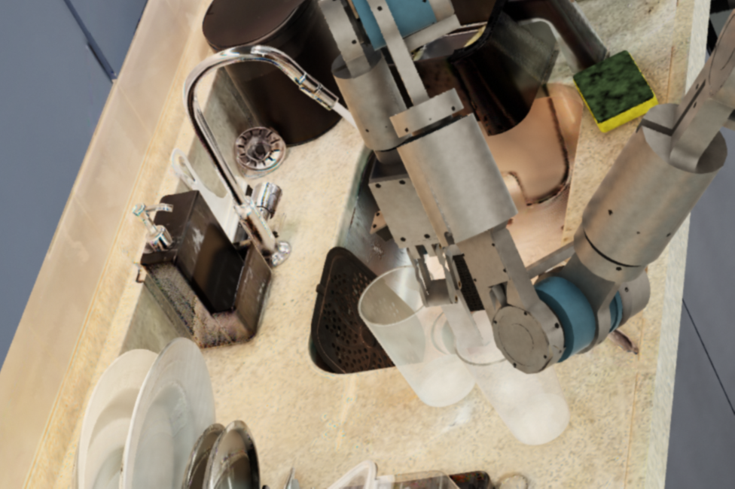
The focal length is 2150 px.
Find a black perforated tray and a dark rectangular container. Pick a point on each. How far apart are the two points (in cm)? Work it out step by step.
Black perforated tray: at (336, 259), depth ≈ 249.8 cm
Dark rectangular container: at (205, 256), depth ≈ 243.6 cm
Gap across the image ≈ 15.0 cm
Depth gap = 249.8 - 243.6 = 6.2 cm
Distance = sqrt(gap across the image^2 + depth gap^2) = sqrt(15.0^2 + 6.2^2) = 16.2 cm
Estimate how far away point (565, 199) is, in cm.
264.4
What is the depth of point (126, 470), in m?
1.967
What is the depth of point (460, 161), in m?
1.803
